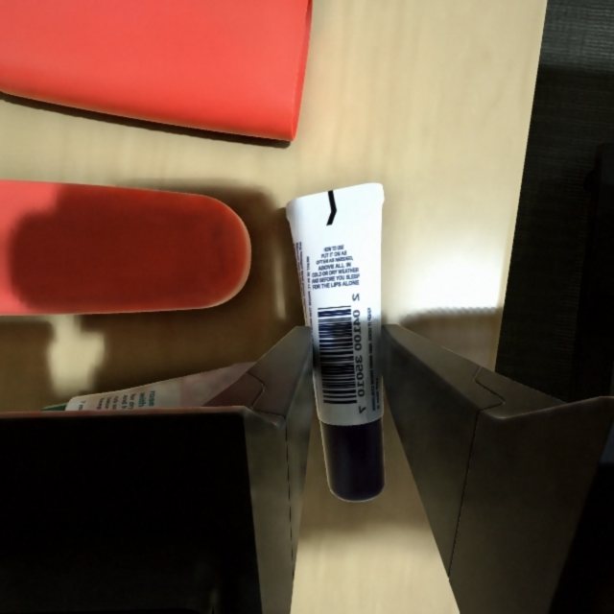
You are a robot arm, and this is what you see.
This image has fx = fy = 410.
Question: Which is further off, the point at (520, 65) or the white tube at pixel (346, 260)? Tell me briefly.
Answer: The farther one is the point at (520, 65).

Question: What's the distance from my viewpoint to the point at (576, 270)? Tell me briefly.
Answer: Close to 87 cm.

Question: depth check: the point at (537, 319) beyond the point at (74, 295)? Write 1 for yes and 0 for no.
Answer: 1

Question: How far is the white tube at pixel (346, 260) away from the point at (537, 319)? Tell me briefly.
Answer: About 92 cm apart.

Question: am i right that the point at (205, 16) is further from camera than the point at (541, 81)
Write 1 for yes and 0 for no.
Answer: 0

